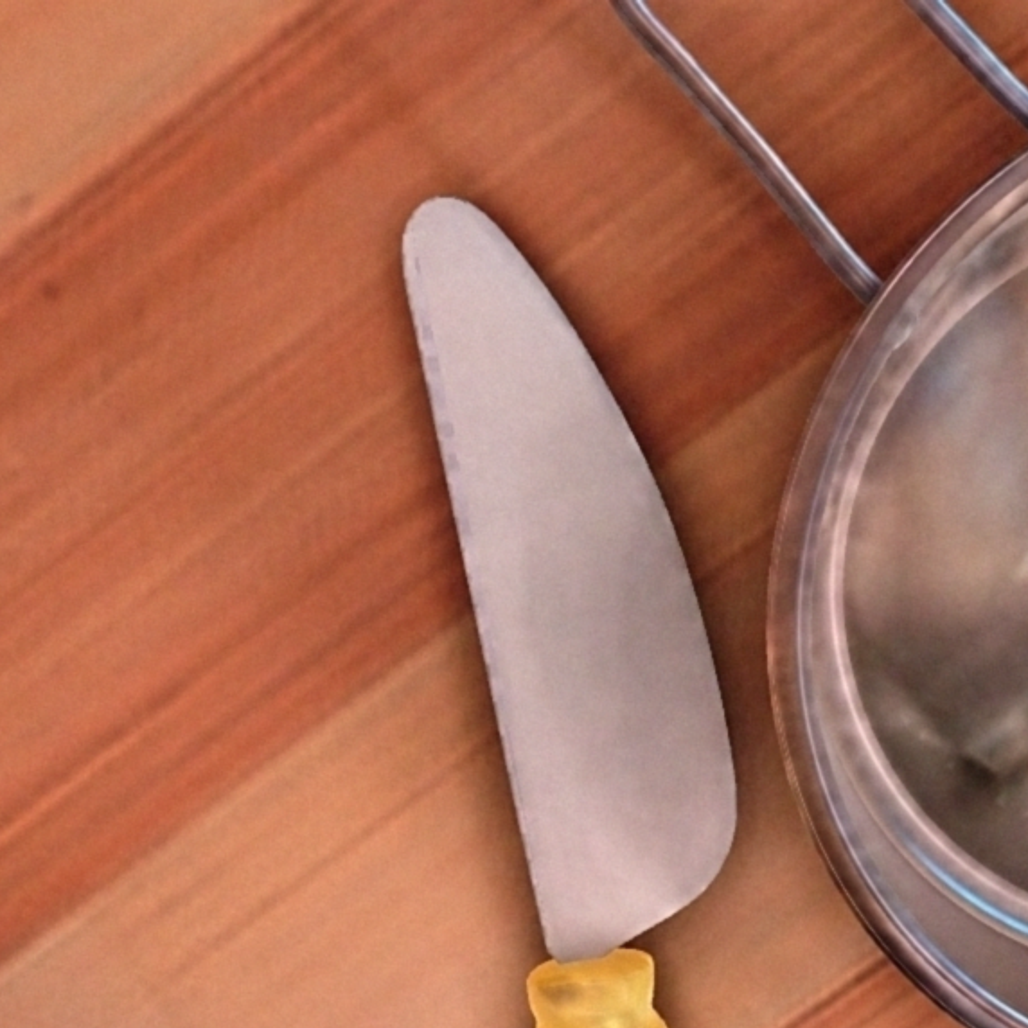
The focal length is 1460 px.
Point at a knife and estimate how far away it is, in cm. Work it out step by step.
Pixel: (601, 608)
Opposite edges: (505, 761), (727, 730)
Apparent span = √((727 - 505)² + (761 - 730)²) = 224 px
Real span ≈ 2.4 cm
Depth = focal length × real span / apparent span = 1460 × 2.4 / 224 = 15.6 cm
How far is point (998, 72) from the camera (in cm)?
12.6
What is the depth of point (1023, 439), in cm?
15.6
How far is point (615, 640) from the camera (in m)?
0.154
